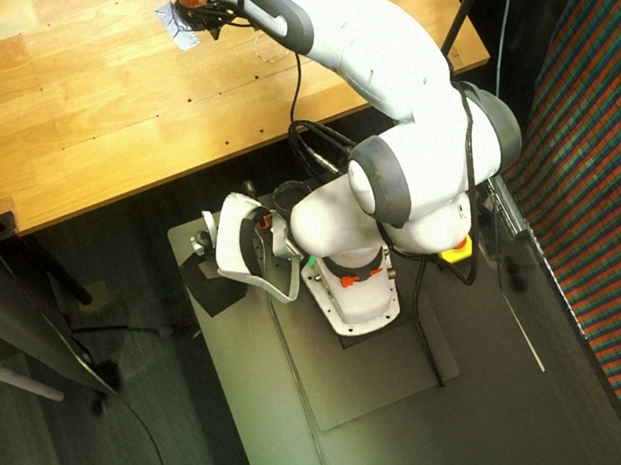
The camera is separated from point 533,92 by 1.9 m.
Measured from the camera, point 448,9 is 1.8 m away.
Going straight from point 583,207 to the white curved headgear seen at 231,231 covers 1.1 m.
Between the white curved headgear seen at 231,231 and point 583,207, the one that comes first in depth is the white curved headgear seen at 231,231.
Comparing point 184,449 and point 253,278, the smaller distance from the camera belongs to point 253,278.
